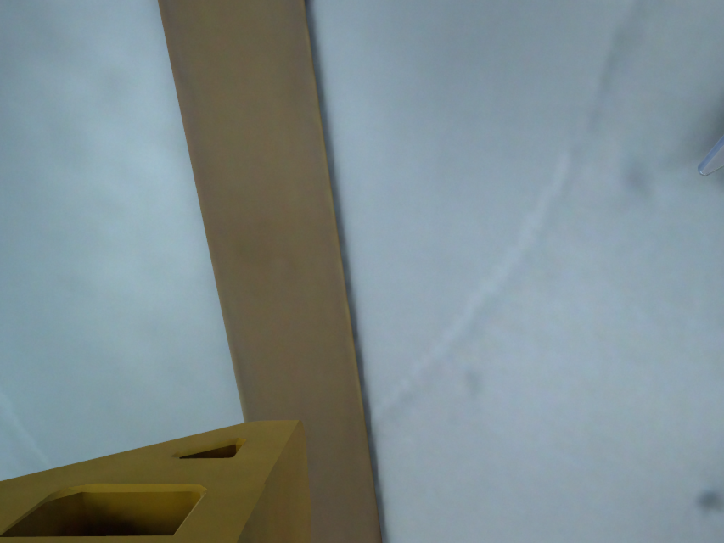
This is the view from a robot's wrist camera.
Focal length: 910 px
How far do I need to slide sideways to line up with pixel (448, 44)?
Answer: left 0.7 centimetres
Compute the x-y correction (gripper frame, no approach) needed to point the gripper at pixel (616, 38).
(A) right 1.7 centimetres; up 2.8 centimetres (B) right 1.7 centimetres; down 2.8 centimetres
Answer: A
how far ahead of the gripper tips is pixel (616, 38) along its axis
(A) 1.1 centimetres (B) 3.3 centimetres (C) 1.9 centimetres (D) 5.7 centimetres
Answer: D
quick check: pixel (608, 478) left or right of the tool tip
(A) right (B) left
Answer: A
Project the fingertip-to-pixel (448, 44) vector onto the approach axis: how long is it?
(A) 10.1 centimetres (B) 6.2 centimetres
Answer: B
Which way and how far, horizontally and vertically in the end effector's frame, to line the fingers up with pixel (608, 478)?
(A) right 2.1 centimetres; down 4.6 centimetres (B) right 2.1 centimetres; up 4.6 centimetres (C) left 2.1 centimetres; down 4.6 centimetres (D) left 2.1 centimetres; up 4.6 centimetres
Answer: A
